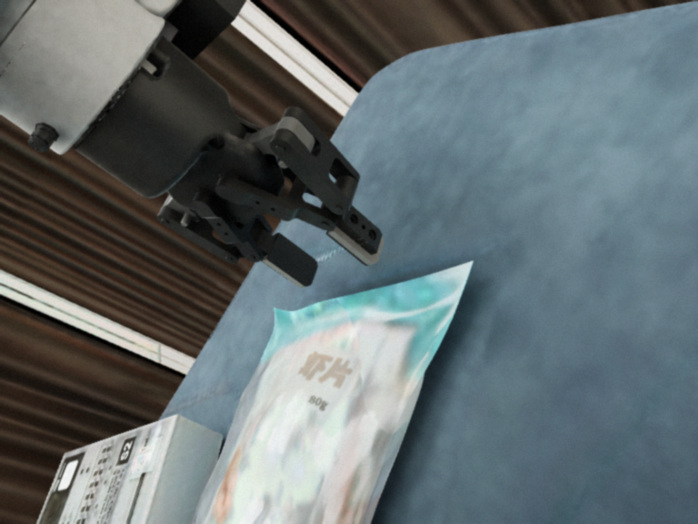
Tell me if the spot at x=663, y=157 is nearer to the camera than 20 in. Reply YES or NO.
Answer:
YES
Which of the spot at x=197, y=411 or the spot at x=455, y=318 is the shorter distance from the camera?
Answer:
the spot at x=455, y=318
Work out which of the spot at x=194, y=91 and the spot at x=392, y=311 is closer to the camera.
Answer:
the spot at x=194, y=91
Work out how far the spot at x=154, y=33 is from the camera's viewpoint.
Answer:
11.4 in
